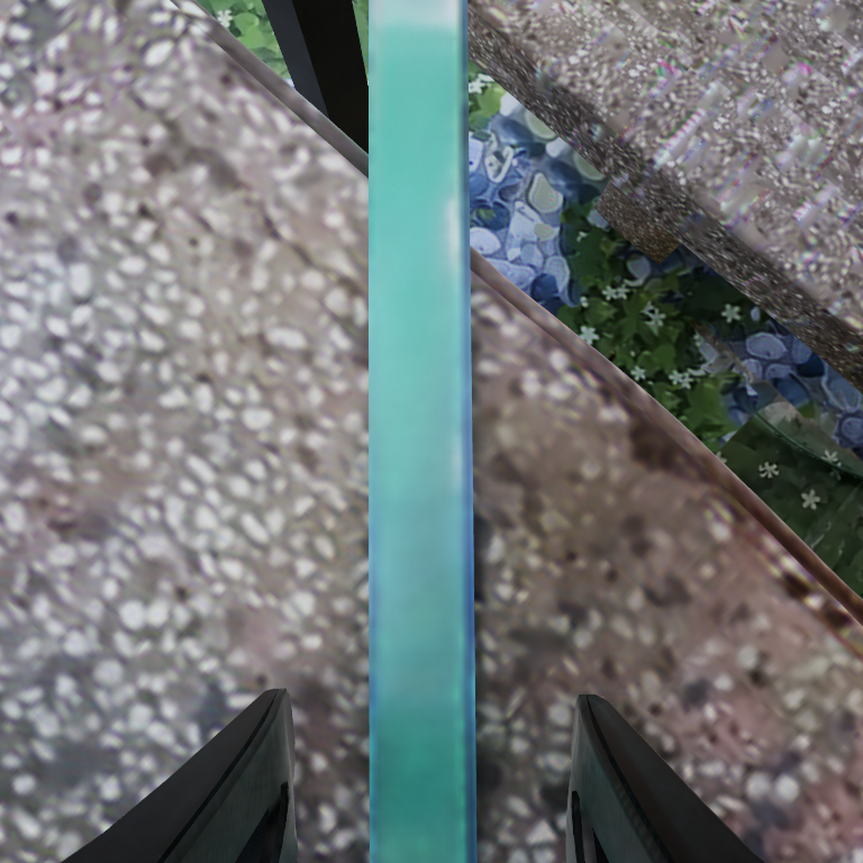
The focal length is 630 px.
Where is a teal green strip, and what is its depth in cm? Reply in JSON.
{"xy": [420, 415], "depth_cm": 10.1}
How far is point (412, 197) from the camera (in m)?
0.104
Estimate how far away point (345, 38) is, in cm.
43.5
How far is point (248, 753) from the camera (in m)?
0.073
